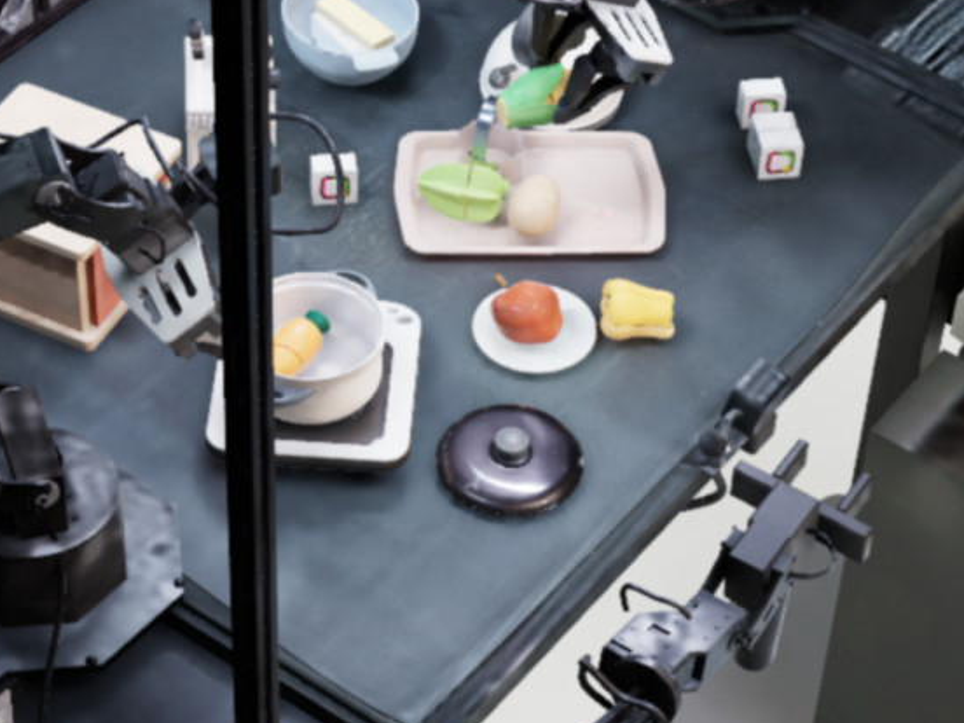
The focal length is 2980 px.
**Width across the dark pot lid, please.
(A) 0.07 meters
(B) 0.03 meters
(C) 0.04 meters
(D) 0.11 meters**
(D) 0.11 meters

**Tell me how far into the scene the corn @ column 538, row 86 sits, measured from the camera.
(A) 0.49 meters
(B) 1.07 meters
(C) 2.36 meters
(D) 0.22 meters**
(C) 2.36 meters

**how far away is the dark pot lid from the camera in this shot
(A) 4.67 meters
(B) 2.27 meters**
(B) 2.27 meters

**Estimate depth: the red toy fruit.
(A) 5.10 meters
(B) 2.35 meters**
(B) 2.35 meters

